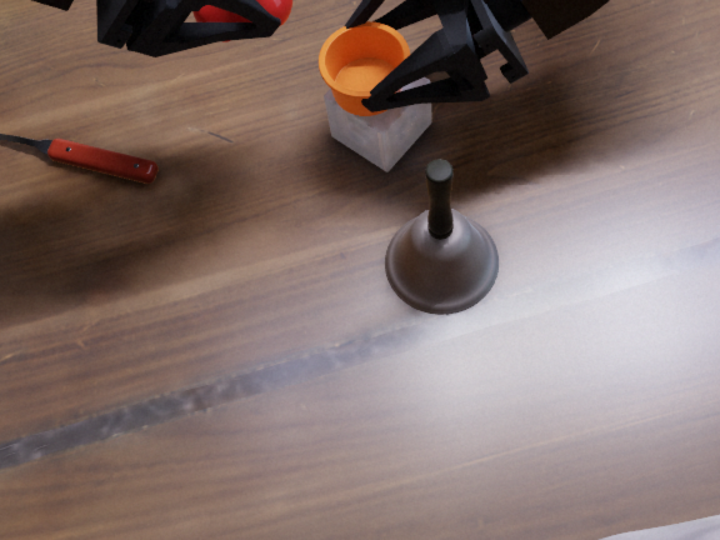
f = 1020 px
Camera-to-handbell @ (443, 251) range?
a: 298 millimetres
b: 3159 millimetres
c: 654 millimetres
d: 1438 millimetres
c

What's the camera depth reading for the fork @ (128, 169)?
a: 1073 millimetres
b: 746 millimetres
b

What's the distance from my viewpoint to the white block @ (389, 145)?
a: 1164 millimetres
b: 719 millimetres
b

